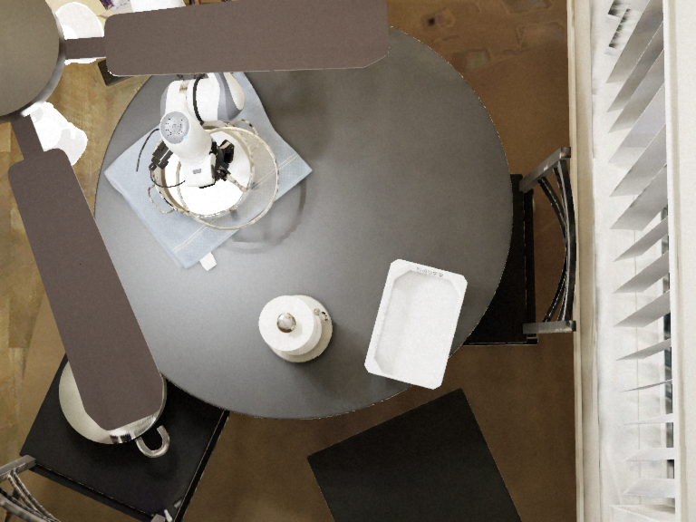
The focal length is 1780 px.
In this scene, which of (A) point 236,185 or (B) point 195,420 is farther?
(B) point 195,420

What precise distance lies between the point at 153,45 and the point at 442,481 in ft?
6.51

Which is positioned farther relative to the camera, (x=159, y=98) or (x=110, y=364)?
(x=159, y=98)

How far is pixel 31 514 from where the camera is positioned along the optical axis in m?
4.34

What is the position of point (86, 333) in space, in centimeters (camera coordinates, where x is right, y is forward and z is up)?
(-44.1, 300.4, -12.1)

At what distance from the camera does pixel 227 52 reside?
304.3 cm

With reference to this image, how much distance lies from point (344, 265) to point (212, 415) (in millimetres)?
597

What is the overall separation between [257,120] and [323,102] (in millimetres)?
171

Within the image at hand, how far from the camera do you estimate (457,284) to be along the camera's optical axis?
4.33 m

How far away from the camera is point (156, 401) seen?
9.807 feet

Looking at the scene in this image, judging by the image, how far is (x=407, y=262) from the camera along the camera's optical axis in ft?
14.25

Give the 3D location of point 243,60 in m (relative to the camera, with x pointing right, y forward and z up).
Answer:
(-0.179, 3.041, 0.342)

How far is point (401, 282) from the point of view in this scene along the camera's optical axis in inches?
174.80

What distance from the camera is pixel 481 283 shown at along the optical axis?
4.43 metres

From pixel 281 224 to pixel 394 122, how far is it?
1.256 feet

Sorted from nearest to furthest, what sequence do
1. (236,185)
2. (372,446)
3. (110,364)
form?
(110,364)
(236,185)
(372,446)

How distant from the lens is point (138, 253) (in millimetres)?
4489

